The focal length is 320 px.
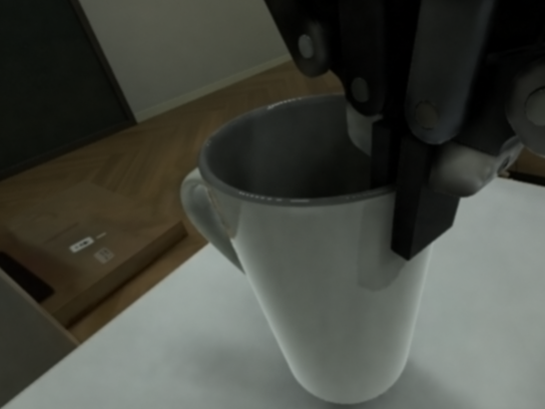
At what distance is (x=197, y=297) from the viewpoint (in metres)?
0.278

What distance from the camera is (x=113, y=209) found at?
1701mm

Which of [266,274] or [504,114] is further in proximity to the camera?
[266,274]

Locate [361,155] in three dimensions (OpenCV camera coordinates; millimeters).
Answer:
(45, -22, 149)

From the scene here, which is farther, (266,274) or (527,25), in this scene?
(266,274)

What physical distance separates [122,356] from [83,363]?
0.026 meters

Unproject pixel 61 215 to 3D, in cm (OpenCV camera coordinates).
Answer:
(-93.4, 6.1, 174.5)

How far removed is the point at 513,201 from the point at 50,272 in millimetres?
1555

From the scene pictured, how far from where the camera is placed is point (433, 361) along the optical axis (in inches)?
7.38

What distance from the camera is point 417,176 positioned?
2.61 inches

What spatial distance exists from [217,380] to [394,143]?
20.3 cm

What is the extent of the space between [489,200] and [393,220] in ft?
0.948

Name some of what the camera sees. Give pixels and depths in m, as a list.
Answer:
- white mug (292, 183): 0.160 m

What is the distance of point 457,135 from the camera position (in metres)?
0.058

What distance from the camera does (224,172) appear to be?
0.126m

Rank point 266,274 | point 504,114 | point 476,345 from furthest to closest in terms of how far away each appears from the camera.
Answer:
point 476,345
point 266,274
point 504,114

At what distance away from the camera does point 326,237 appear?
0.082m

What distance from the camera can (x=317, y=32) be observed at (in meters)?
0.072
